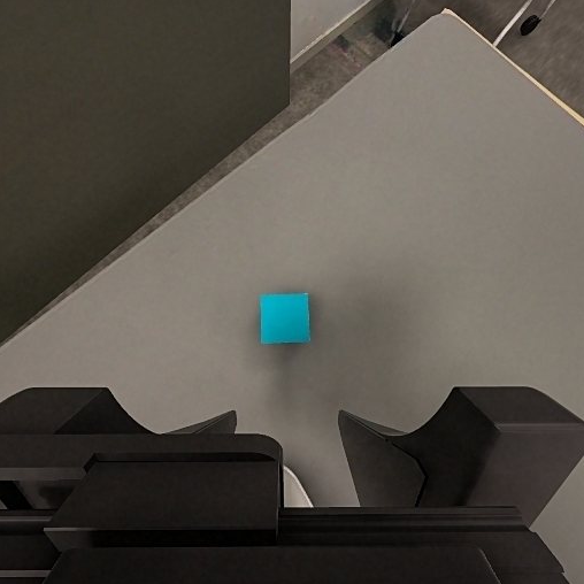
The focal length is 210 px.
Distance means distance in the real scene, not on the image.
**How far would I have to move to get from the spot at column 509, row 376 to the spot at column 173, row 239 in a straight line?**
37.3 cm.

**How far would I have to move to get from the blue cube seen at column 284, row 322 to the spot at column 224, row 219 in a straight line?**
13.5 cm.

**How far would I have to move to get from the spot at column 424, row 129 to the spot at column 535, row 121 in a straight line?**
13.9 cm.

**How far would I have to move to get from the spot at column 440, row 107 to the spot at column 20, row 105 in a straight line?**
90.5 cm.

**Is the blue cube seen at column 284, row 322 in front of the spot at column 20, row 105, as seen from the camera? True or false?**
True.

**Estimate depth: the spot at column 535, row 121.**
25.8 cm.

